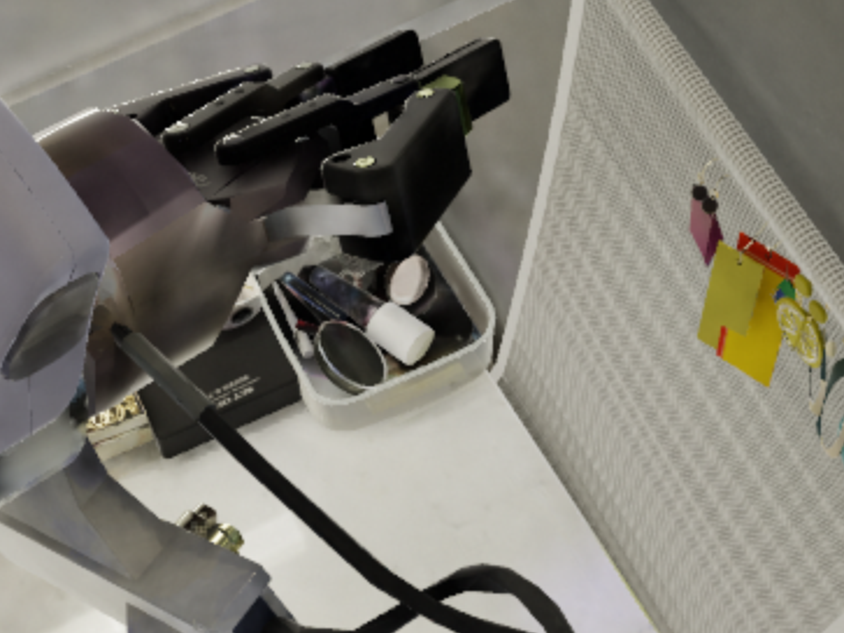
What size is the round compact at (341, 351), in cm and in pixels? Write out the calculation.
True span ≈ 5.9 cm
Opposite edges: (318, 328), (376, 386)
Apparent span = √((376 − 318)² + (386 − 328)²) = 82 px
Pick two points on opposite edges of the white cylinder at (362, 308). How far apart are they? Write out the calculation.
True span ≈ 10.7 cm
Opposite edges: (311, 274), (426, 351)
Apparent span = √((426 − 311)² + (351 − 274)²) = 138 px
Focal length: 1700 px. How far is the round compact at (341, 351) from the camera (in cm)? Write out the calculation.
Depth = focal length × true span / apparent span = 1700 × 5.9 / 82 = 122.3 cm
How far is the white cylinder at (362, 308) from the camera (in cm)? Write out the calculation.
Depth = focal length × true span / apparent span = 1700 × 10.7 / 138 = 131.8 cm
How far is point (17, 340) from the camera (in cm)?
37.6
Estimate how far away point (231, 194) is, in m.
0.46
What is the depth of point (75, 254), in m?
0.37
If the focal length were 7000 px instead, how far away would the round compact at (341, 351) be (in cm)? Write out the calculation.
Depth = focal length × true span / apparent span = 7000 × 5.9 / 82 = 503.7 cm
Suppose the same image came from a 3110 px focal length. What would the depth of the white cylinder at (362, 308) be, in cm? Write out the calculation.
Depth = focal length × true span / apparent span = 3110 × 10.7 / 138 = 241.1 cm
